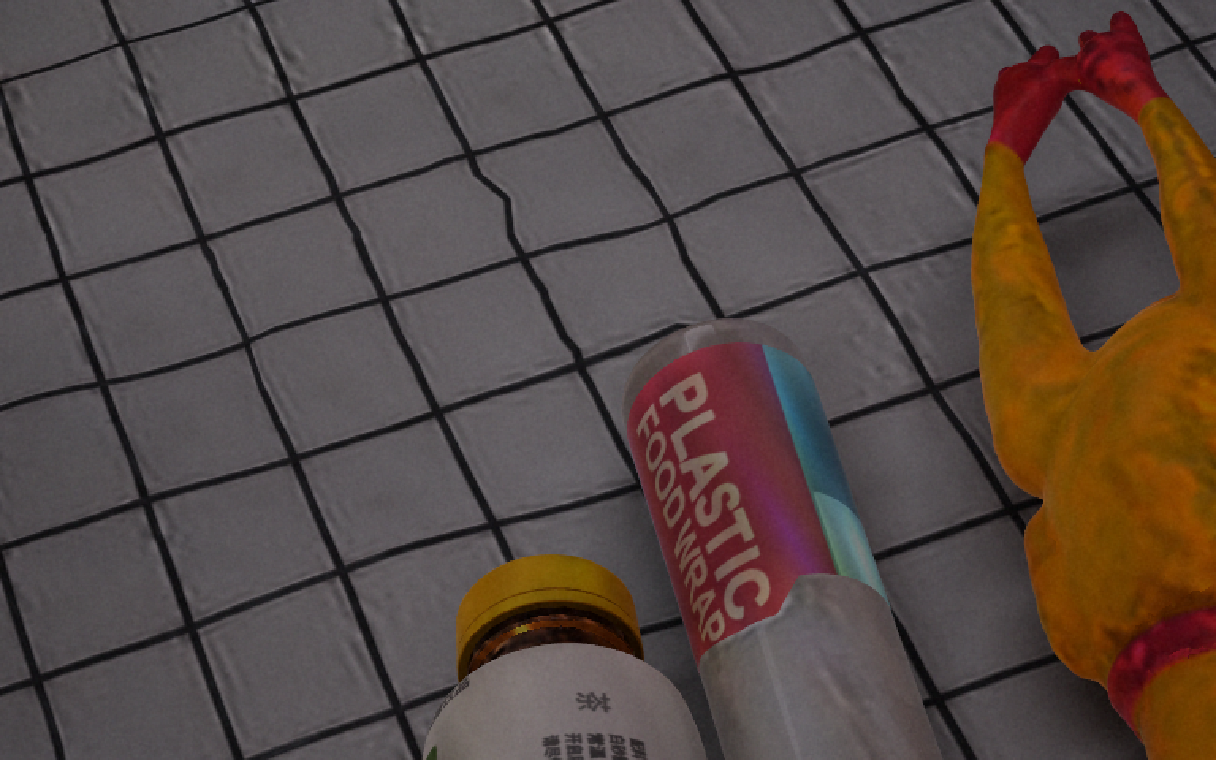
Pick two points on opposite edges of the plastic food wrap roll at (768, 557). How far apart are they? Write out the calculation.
Physical span: about 4.5 cm
Edges: (674, 590), (862, 526)
Span in the image = sqrt((862 - 674)^2 + (590 - 526)^2) = 199 px
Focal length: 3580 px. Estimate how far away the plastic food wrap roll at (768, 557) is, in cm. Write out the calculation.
Depth = focal length * physical span / span in the image = 3580 * 4.5 / 199 = 81.0 cm
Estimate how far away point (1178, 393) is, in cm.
78.1
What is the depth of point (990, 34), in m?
0.990
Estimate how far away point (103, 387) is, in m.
0.927
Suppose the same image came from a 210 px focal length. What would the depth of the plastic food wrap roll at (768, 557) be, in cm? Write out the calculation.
Depth = focal length * physical span / span in the image = 210 * 4.5 / 199 = 4.7 cm
